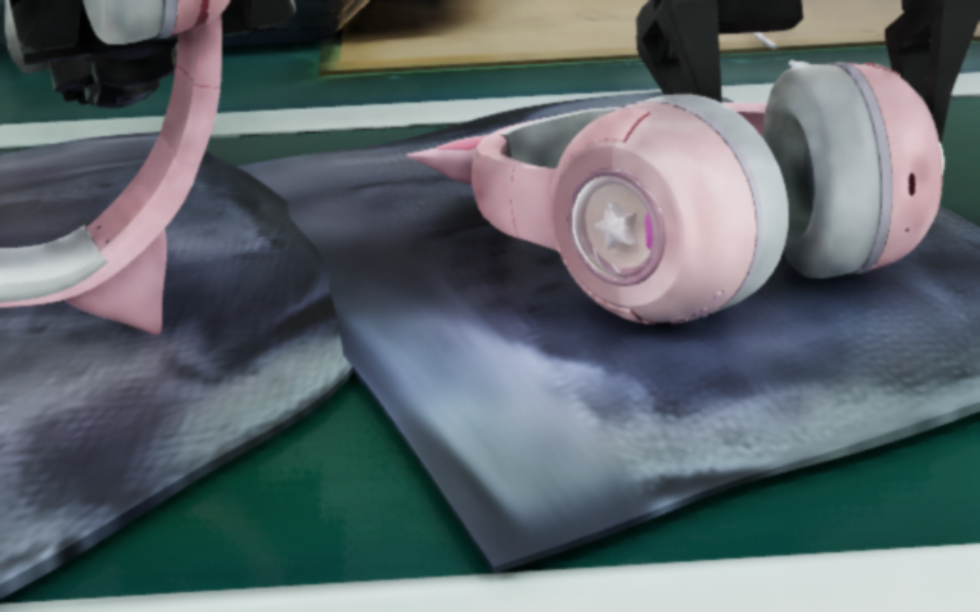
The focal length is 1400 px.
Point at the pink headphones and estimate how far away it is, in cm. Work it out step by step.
Pixel: (754, 195)
Edge pixels: (523, 238), (942, 153)
Size in pixels = sqrt((942 - 523)^2 + (238 - 153)^2) = 428 px
Physical size: about 16.9 cm
Distance from the camera = focal length * physical size / size in pixels = 1400 * 16.9 / 428 = 55.3 cm
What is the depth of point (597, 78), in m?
0.871
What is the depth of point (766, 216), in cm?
52.3
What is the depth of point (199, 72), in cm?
50.9
